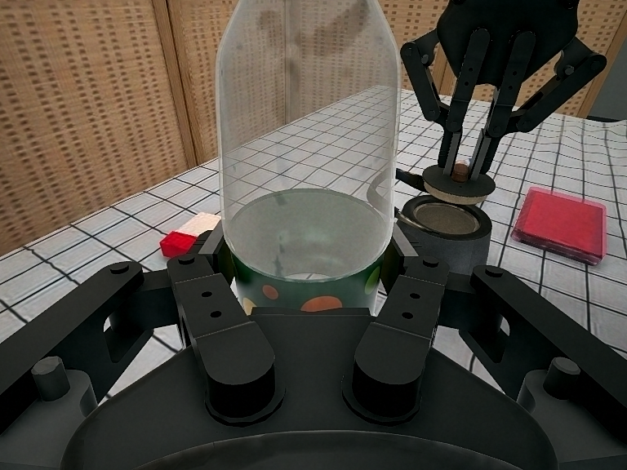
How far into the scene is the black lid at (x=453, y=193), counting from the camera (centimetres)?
27.4 cm.
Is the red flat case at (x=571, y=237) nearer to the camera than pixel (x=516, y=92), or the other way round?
Pixel (x=516, y=92).
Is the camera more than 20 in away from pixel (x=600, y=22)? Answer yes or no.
Yes.
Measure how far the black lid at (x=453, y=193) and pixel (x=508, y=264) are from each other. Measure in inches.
5.2 in.
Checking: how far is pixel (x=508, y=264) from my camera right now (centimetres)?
35.1 cm.
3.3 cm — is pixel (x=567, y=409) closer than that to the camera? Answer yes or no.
No.
